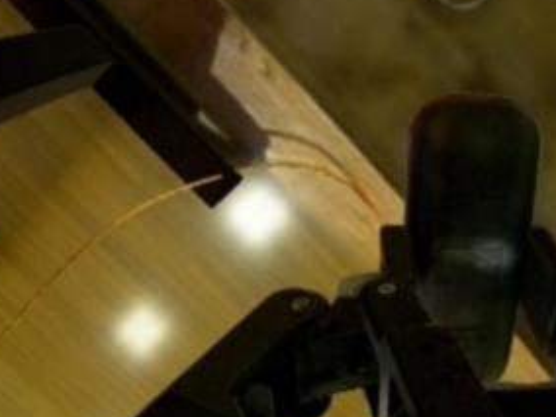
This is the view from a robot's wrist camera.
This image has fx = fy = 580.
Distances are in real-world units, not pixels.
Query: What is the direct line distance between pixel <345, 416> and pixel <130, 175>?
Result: 65.7 cm
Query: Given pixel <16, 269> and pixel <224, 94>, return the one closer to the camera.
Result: pixel <224, 94>
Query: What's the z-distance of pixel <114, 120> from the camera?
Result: 100.1 cm
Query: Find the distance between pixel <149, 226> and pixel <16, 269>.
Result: 32.9 cm
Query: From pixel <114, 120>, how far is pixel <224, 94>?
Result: 20.3 cm
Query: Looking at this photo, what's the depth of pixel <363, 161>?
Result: 97.5 cm
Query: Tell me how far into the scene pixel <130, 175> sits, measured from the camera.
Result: 103.4 cm
